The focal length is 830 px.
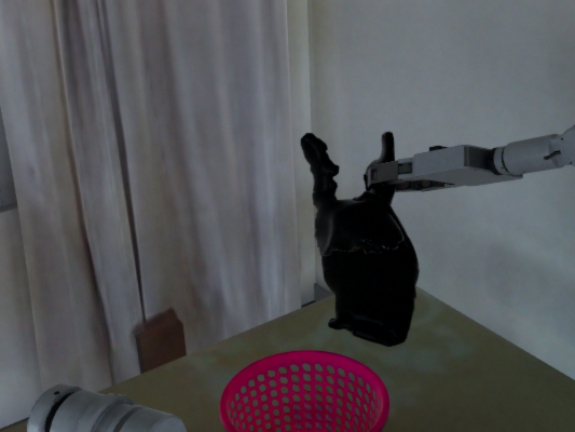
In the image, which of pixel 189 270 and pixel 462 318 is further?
pixel 189 270

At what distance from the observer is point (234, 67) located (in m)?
2.629

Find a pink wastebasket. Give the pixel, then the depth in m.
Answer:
[318, 420], 1.543 m

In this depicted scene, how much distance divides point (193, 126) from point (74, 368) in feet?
2.898

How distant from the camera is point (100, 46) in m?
2.288

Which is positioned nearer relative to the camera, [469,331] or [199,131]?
[469,331]

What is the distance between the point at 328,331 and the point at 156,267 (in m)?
0.838

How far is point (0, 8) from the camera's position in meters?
2.202

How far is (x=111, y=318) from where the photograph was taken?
2.695m

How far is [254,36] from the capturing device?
102.83 inches

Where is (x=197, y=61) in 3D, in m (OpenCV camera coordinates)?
(-0.273, -0.471, 2.544)

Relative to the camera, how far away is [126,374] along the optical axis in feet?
9.091

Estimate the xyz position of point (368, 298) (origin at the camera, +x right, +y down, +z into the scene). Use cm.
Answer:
(16.7, 17.0, 171.4)

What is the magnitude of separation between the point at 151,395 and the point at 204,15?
3.949 ft

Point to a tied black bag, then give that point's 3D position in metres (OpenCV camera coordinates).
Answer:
(359, 271), at (0.146, 0.112, 1.682)

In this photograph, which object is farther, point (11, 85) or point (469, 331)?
point (11, 85)

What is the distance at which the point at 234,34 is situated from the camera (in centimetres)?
258.4

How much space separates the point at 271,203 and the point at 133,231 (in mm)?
521

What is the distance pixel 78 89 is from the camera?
2.348 meters
